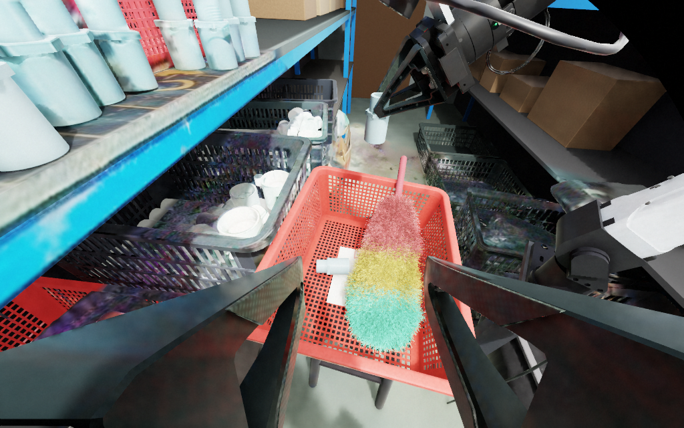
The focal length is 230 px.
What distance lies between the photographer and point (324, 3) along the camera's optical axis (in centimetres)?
108.2

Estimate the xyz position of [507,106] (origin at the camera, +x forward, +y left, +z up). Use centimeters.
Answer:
(142.0, -103.6, 66.9)

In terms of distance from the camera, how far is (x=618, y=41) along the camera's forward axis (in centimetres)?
14.3

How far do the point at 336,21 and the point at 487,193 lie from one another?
107.5 centimetres

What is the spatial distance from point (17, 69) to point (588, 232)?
0.516 metres

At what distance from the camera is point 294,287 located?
79 millimetres

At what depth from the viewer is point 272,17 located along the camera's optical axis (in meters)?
0.815

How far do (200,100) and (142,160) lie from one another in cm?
8.9

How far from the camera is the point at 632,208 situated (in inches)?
10.05

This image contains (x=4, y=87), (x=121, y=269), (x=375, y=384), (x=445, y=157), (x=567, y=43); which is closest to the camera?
(x=4, y=87)

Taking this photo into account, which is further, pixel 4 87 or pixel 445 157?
pixel 445 157

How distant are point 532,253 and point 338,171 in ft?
1.314

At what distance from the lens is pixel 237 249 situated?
29.5 cm

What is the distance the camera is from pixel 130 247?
13.87 inches

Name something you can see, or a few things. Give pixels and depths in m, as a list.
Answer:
- pipe adapter (223,45): 0.258 m
- multicolor feather duster (382,317): 0.315 m
- blue-edged shelf (72,226): 0.130 m
- red plastic basket (47,304): 0.421 m

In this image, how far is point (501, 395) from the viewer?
0.213ft

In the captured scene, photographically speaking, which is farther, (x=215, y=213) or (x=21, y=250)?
(x=215, y=213)

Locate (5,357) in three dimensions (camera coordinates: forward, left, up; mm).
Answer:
(26, 38, -16)
